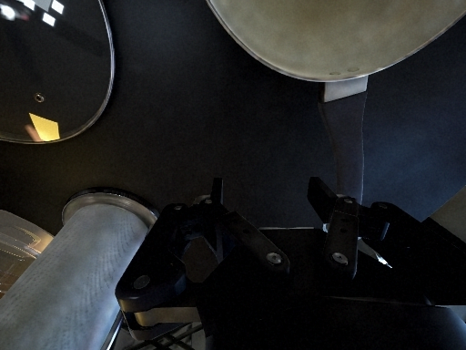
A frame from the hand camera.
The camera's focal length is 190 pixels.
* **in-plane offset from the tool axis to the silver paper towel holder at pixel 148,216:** 6.9 inches left and 5.0 inches down.
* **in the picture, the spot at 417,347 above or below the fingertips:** Below.
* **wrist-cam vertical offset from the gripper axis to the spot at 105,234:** 4.6 inches down.
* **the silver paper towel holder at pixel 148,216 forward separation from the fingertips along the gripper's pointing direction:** 5.0 inches.
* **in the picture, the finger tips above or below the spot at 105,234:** Above.
